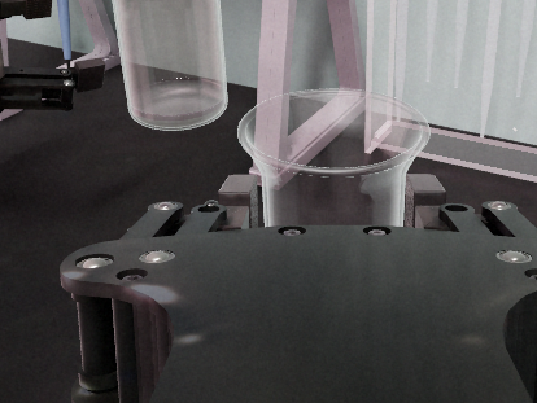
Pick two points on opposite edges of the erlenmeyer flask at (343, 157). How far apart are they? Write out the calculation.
Physical size ≈ 3.6 cm
Edge pixels: (251, 157), (415, 157)
Size in pixels = 415 - 251 = 164 px
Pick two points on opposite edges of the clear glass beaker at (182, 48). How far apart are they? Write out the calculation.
Physical size ≈ 8.4 cm
Edge pixels: (120, 54), (222, 45)
Size in pixels = sqrt((222 - 120)^2 + (54 - 45)^2) = 102 px
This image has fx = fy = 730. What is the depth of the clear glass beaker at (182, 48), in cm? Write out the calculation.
Depth = focal length * physical size / size in pixels = 730 * 8.4 / 102 = 60.1 cm
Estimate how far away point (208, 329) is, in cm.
9.7
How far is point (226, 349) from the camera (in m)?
0.09
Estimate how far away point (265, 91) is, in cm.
52.2
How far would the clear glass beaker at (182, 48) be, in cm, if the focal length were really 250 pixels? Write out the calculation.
Depth = focal length * physical size / size in pixels = 250 * 8.4 / 102 = 20.6 cm
